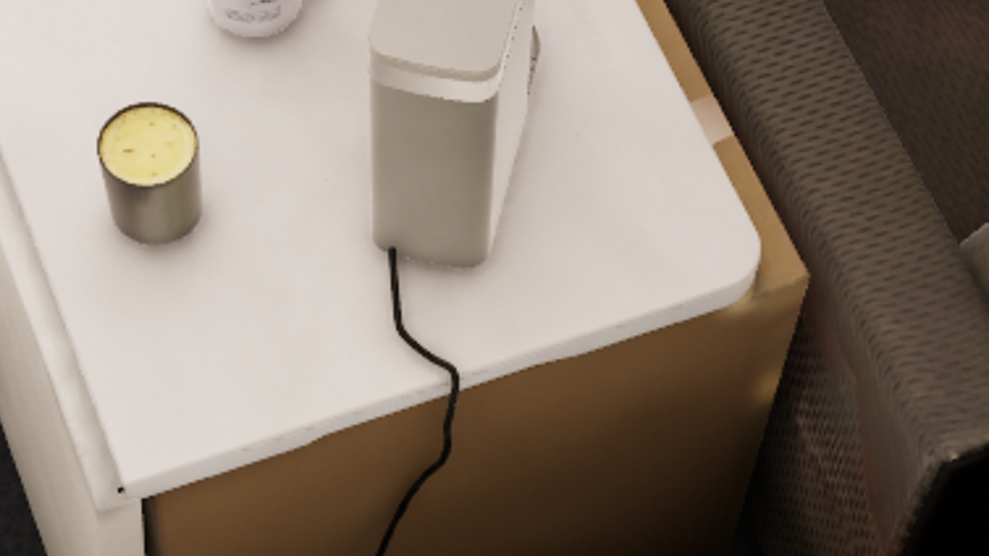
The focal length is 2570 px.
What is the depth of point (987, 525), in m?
2.390
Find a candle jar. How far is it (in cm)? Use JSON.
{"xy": [142, 192], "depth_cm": 220.4}
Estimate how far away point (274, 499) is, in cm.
231.2
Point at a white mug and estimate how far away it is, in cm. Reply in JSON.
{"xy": [253, 11], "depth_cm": 235.4}
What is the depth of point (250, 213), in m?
2.301
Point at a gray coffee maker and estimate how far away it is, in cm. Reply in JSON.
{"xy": [428, 182], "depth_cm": 215.7}
